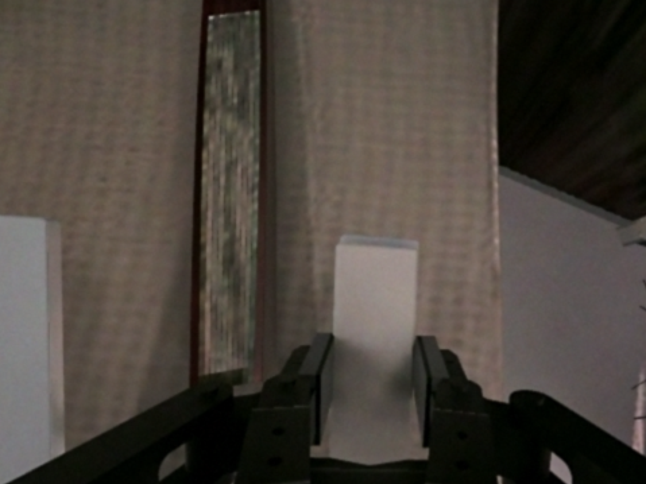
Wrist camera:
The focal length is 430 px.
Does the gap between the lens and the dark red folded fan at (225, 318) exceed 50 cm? no
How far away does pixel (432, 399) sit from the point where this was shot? 11.5 cm
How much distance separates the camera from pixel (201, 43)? 23.3 cm
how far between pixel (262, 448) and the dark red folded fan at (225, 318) 12.3 cm
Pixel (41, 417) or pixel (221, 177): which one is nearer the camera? pixel (41, 417)
